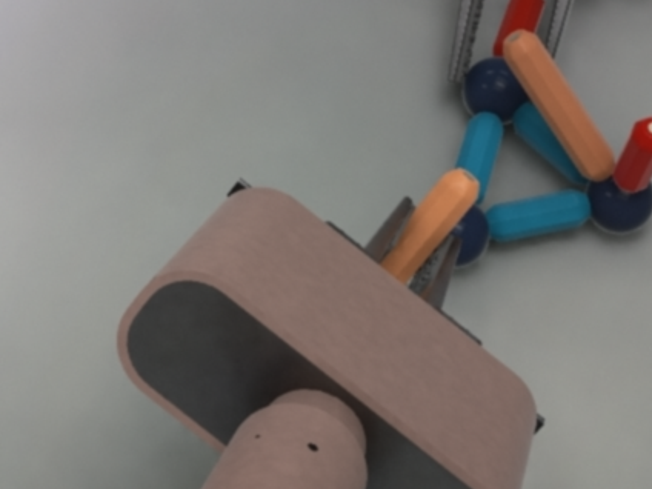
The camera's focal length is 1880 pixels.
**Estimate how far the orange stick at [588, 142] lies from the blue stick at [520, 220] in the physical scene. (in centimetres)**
4.9 centimeters

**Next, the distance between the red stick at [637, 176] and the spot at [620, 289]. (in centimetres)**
6.4 centimeters

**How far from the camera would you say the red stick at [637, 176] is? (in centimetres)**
86.2 centimeters

